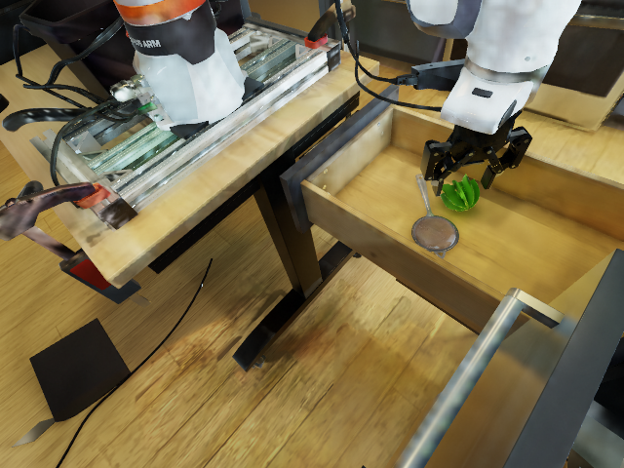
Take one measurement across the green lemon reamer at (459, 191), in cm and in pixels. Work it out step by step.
Physical span ≈ 5.4 cm
Endpoints: (454, 180), (468, 209)
Apparent span = √((468 - 454)² + (209 - 180)²) = 32 px
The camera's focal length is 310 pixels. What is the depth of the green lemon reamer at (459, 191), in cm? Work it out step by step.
Depth = focal length × physical span / apparent span = 310 × 5.4 / 32 = 52.3 cm
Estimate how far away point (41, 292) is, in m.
1.34
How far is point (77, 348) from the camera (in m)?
1.15
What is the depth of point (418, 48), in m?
1.69
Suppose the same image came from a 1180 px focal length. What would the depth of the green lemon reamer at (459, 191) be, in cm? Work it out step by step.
Depth = focal length × physical span / apparent span = 1180 × 5.4 / 32 = 199.1 cm
